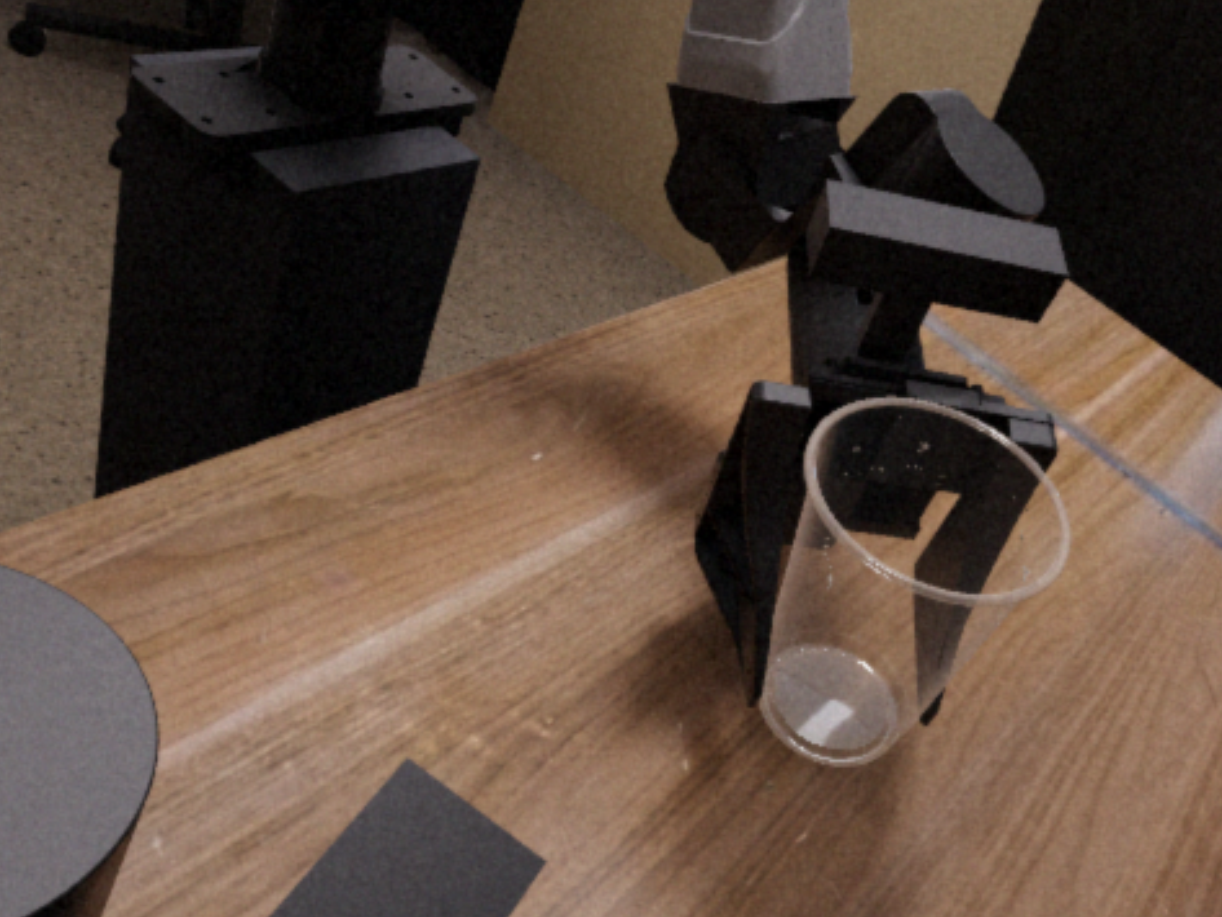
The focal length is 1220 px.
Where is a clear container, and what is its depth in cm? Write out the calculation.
Pixel: (931, 479)
Edges: (804, 501), (968, 659)
Size in pixels = sqrt((968 - 804)^2 + (659 - 501)^2) = 228 px
Actual size ≈ 7.9 cm
Distance from the camera = focal length * actual size / size in pixels = 1220 * 7.9 / 228 = 42.3 cm
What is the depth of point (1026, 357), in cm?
87.4
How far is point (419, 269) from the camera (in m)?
0.79
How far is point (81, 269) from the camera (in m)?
1.83
